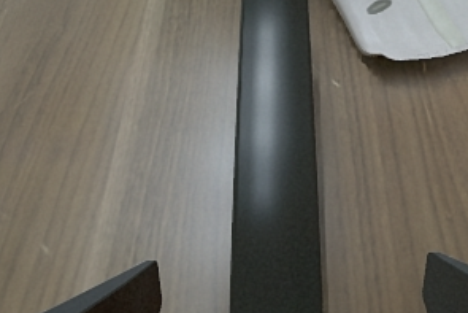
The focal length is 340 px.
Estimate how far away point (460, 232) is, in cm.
15.9
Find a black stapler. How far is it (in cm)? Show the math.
Pixel: (280, 269)
Edge pixels: (235, 151), (315, 147)
Apparent span = √((315 − 235)² + (151 − 147)²) = 80 px
Real span ≈ 2.9 cm
Distance = focal length × real span ÷ apparent span = 340 × 2.9 ÷ 80 = 12.3 cm
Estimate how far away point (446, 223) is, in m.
0.161
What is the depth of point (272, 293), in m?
0.112
